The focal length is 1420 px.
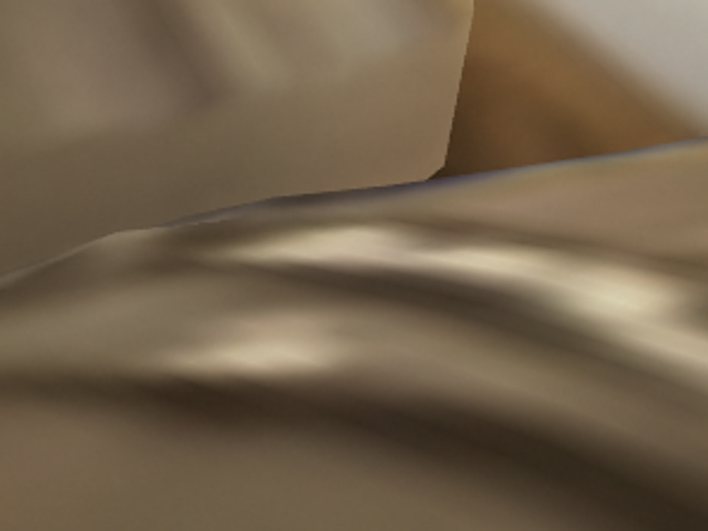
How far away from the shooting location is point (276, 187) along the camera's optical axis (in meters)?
0.139

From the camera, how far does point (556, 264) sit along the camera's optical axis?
106mm

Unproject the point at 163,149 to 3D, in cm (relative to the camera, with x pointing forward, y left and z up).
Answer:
(12.6, 1.7, 1.0)

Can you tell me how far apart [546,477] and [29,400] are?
0.036m

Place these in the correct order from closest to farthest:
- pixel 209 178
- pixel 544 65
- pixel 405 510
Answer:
pixel 405 510 → pixel 209 178 → pixel 544 65

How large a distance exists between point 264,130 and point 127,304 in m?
0.030

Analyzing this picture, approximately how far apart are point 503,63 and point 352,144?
4.2 cm

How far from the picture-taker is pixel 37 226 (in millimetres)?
125

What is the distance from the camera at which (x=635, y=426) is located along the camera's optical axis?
0.084m

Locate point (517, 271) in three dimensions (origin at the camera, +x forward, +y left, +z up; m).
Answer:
(0.105, -0.012, 0.000)

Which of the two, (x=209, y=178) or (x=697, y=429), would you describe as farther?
(x=209, y=178)

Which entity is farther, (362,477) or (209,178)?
(209,178)

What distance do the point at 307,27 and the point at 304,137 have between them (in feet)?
0.037

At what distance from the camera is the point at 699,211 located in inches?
4.43

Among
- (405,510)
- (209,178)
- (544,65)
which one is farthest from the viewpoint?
(544,65)

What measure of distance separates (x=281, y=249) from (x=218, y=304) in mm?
11

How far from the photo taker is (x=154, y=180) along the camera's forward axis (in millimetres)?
128

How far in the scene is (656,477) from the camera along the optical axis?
0.080m

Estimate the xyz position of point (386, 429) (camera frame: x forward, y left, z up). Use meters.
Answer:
(0.087, -0.002, -0.010)

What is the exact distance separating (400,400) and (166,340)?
0.067ft

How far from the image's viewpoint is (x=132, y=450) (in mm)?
90

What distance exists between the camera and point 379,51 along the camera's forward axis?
13.8cm

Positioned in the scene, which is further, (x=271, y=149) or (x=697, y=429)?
(x=271, y=149)
